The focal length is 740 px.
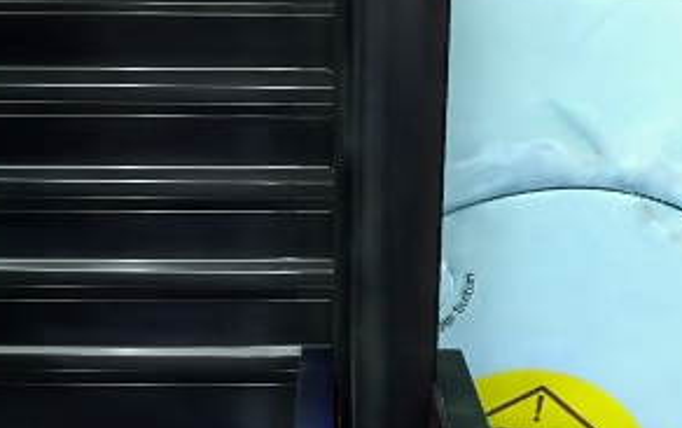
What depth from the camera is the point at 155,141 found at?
13.3 centimetres

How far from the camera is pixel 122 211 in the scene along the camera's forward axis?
13.7 centimetres

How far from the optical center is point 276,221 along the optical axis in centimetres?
13.8

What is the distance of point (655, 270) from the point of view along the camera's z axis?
17.5cm

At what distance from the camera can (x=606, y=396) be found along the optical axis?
184mm

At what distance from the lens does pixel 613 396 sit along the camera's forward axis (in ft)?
0.603

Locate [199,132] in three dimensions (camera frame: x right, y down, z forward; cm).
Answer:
(-2.5, -1.5, 13.3)

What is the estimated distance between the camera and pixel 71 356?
5.64 inches

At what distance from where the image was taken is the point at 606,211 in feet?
0.562

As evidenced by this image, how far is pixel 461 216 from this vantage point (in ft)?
0.568
